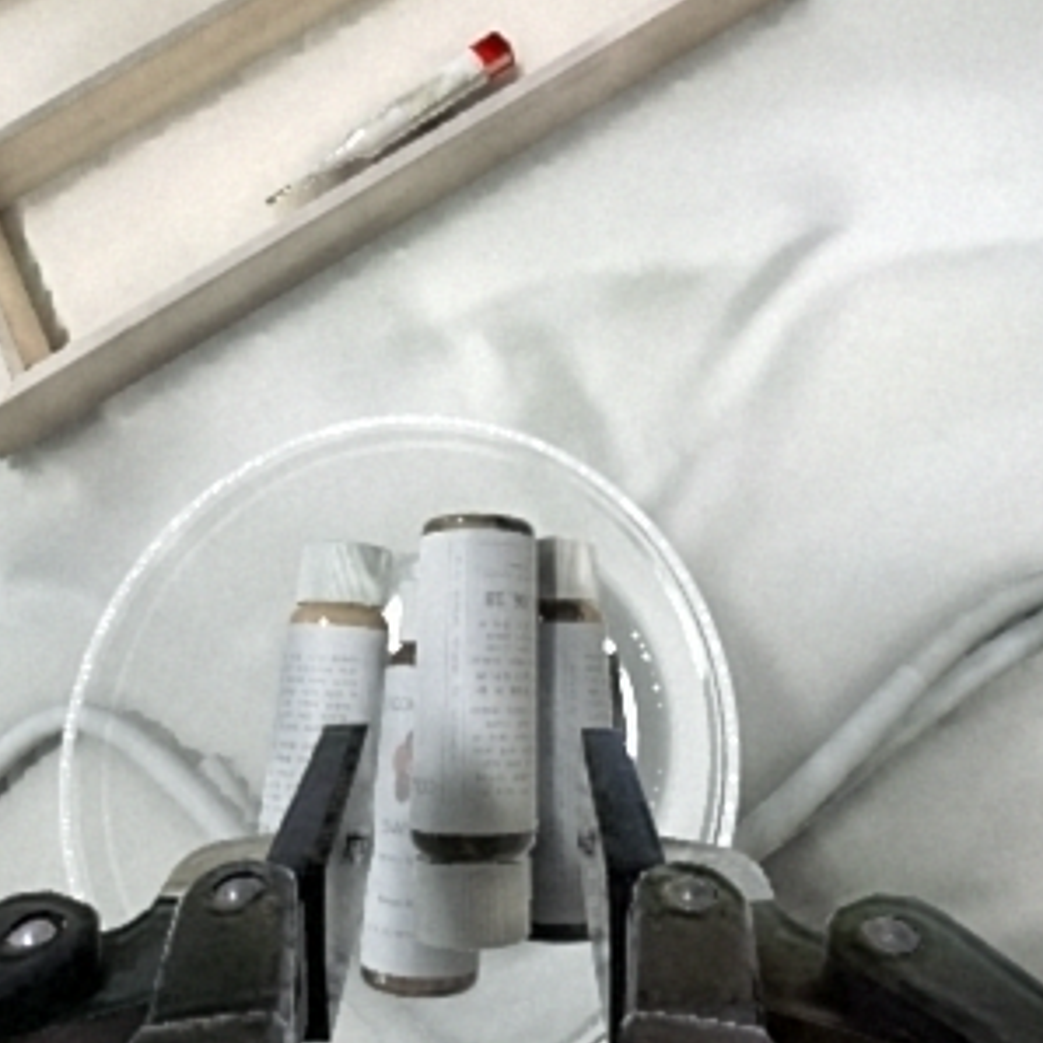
I'm curious how wide the small bottle at x=456, y=740 is. Give it in centimeters. Reply in plain English. Answer: To fit around the small bottle at x=456, y=740, the fingers should spread 2.3 cm.
Tell me the distance from the viewpoint to the divided tray at x=47, y=194. Give it in centimeters. Reply in plain English. Answer: Relative to the camera, the divided tray at x=47, y=194 sits at a depth of 30.6 cm.
